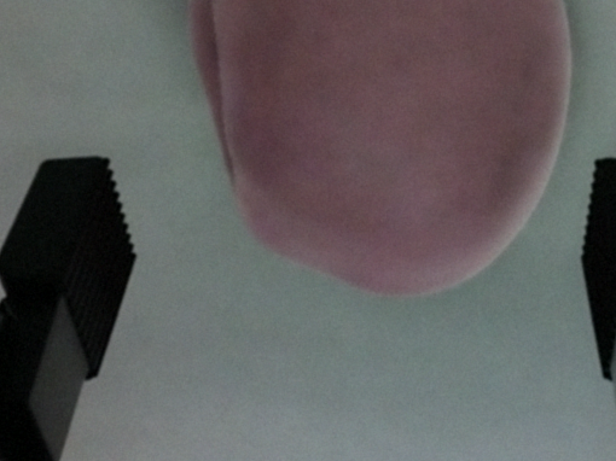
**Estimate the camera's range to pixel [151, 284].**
Looks like 0.239 meters.

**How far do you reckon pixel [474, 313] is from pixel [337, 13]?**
Best guess: 0.104 meters.

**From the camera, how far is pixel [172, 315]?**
The camera is 0.245 meters from pixel [172, 315].

